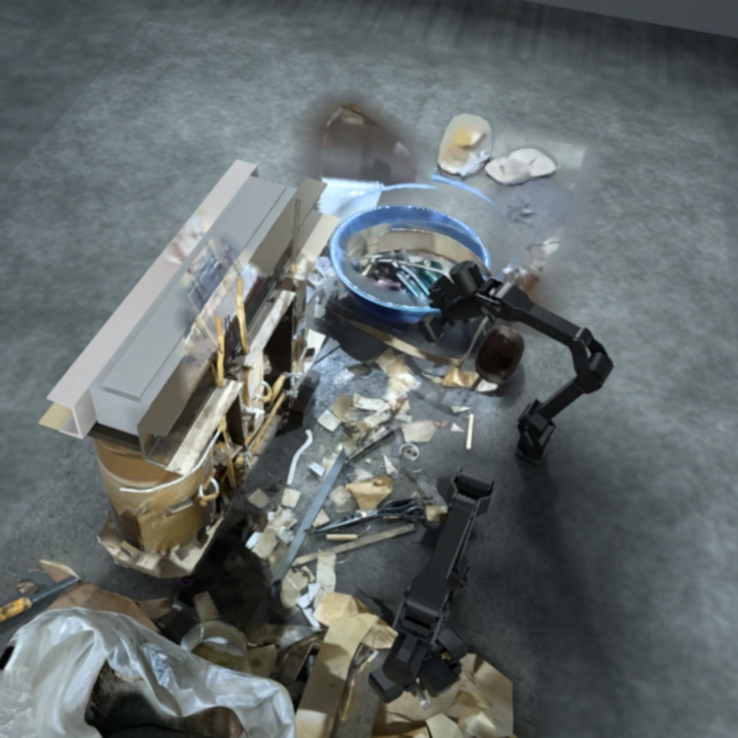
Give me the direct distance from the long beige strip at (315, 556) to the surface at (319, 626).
Approximately 0.5 ft
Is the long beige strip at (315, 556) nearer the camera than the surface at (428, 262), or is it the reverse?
The long beige strip at (315, 556)
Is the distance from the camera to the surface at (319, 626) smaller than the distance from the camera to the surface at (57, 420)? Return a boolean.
False
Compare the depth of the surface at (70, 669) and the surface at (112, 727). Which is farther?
The surface at (112, 727)
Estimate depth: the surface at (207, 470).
Approximately 5.3 ft
